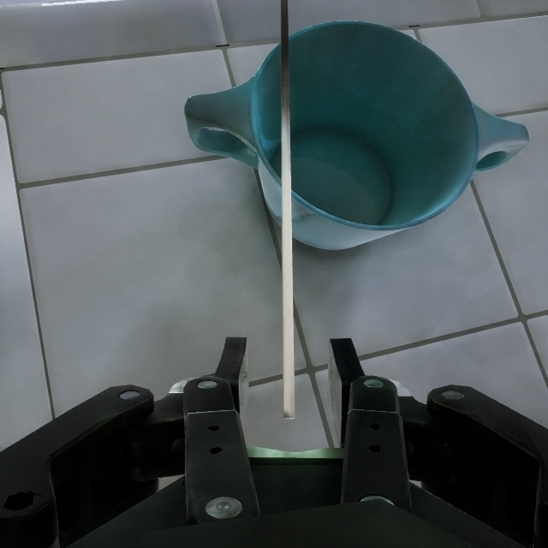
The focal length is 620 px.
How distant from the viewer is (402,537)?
0.214ft

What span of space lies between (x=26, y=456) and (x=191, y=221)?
177 mm

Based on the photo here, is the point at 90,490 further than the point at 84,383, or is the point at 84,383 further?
the point at 84,383

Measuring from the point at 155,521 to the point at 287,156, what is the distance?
0.153 metres

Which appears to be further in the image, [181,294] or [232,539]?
[181,294]

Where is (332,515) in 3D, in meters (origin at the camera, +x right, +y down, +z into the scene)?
(0.007, 0.027, 0.069)

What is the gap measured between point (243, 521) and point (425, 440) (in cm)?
9.0

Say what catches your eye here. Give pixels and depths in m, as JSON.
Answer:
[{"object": "wooden stick", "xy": [288, 406], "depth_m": 0.201}, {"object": "teal bowl", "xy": [390, 150], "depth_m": 0.303}]

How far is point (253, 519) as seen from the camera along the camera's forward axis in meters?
0.070

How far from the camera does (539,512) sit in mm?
110

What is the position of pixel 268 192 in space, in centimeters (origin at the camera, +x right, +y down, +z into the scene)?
(-0.2, -3.5, 26.2)

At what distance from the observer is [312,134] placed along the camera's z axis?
12.11 inches

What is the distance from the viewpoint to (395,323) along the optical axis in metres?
0.290

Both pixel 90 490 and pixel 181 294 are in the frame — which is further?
pixel 181 294

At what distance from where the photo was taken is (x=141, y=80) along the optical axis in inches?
12.10

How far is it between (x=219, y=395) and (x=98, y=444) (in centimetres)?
3.1

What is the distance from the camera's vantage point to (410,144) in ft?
0.956

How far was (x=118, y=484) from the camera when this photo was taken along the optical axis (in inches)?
6.02
